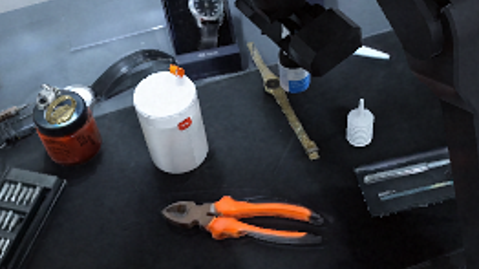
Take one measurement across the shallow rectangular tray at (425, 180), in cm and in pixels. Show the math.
Physical span ≈ 9.3 cm
Edges: (362, 192), (444, 173)
Span in the image = √((444 - 362)² + (192 - 173)²) = 84 px
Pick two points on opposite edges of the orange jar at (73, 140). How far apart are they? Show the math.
Physical span ≈ 5.8 cm
Edges: (47, 151), (98, 131)
Span in the image = √((98 - 47)² + (151 - 131)²) = 55 px
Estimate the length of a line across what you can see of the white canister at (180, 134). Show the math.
Physical span ≈ 6.3 cm
Edges: (146, 142), (204, 130)
Span in the image = √((204 - 146)² + (142 - 130)²) = 59 px
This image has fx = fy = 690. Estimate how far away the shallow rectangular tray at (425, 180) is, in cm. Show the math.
Depth = focal length × physical span / span in the image = 690 × 9.3 / 84 = 76.4 cm
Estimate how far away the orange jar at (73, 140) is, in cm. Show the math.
Depth = focal length × physical span / span in the image = 690 × 5.8 / 55 = 72.8 cm
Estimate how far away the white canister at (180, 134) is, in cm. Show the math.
Depth = focal length × physical span / span in the image = 690 × 6.3 / 59 = 73.7 cm
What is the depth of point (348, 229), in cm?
72.3
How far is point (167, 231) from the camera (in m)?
0.727
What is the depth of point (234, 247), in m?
0.714
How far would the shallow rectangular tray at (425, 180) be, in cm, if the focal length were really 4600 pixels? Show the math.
Depth = focal length × physical span / span in the image = 4600 × 9.3 / 84 = 509.3 cm
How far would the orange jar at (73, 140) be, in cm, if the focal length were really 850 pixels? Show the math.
Depth = focal length × physical span / span in the image = 850 × 5.8 / 55 = 89.6 cm
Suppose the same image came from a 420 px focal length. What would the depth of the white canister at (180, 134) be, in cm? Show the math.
Depth = focal length × physical span / span in the image = 420 × 6.3 / 59 = 44.8 cm
